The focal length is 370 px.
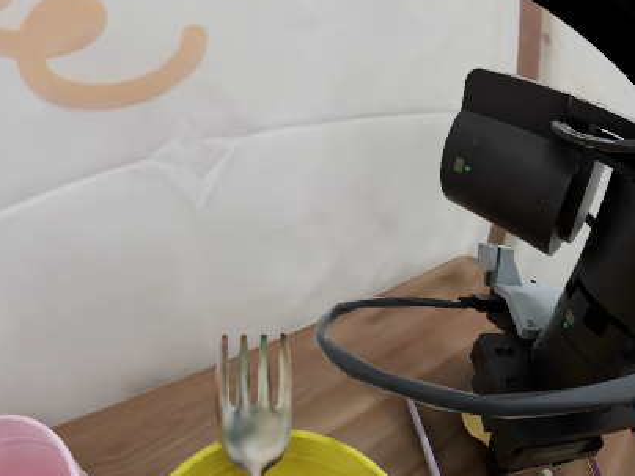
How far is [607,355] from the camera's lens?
0.113m

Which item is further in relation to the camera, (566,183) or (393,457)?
(393,457)

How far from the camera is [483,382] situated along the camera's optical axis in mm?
160

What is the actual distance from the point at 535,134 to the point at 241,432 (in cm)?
15.6

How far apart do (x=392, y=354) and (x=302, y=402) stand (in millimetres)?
88

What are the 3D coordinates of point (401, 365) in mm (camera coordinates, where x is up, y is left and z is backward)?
(-100, -70, -282)

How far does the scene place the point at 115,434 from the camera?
204 millimetres

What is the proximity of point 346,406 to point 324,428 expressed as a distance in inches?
0.98

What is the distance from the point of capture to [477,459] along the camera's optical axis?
21.0 centimetres

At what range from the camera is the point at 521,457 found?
0.129 meters

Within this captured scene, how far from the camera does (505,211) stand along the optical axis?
144 mm

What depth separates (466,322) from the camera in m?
0.329

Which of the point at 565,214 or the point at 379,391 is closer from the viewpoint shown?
the point at 565,214

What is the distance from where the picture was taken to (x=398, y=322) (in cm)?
32.4

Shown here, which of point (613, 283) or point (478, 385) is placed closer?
point (613, 283)

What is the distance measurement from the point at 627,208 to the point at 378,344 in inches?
9.10

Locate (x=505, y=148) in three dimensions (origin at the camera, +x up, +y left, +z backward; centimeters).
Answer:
(3.8, -7.7, -13.6)
